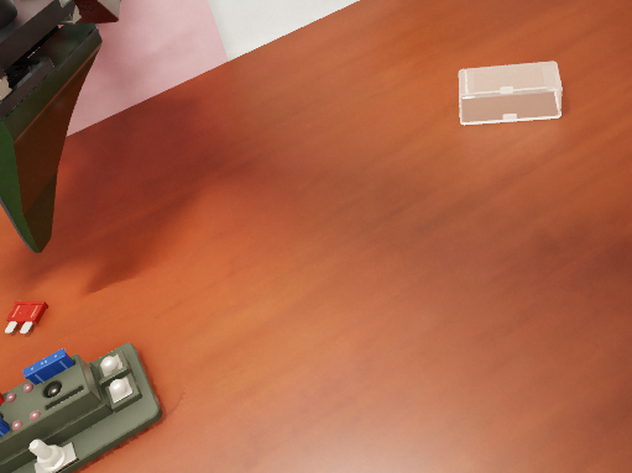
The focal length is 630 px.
Please determine how far apart the blue fuse at pixel [37, 376] and the clear plastic fuse box cover at pixel [500, 99] are. Give it in cm. Number only.
Answer:
29
When you look at this photo, can you tell me which of the two, the clear plastic fuse box cover at pixel [500, 99] or the blue fuse at pixel [37, 376], is positioned farther away from the camera that took it?
Answer:
clear plastic fuse box cover
Camera distance of the red fuse at pixel [22, 310]? Give it in cm. Number only.
Answer:
36
So how far away from us is pixel [257, 135] in this picture? Give it in cm. Number only.
Answer:
43
What's the distance from my viewpoint to pixel [141, 368]? Give it in cm. Number only.
Answer:
32
Could you tell me how far apart pixel [367, 311] and the red fuse at pixel [22, 310] really are? Give it in cm. Number only.
Answer:
19
Answer this for the image: pixel [474, 57] closer to the camera than pixel [367, 311]?
Answer:
no
Is distance camera to pixel [439, 33] smaller than 90cm?
Answer:
yes
